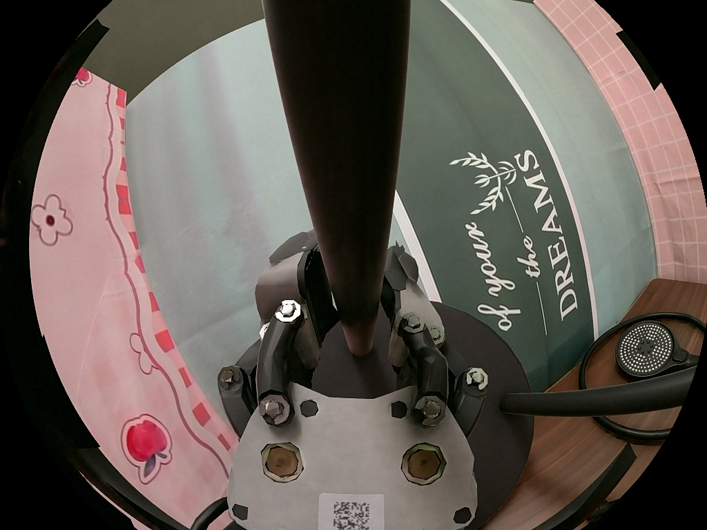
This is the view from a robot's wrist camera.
The actual distance between the point at (x=257, y=387) and the black shower hose at (x=604, y=336) is close to 0.579 meters.
The camera sees the point at (x=257, y=387) at a depth of 0.061 meters.
The black shower hose at (x=604, y=336) sits 0.290 meters from the camera.
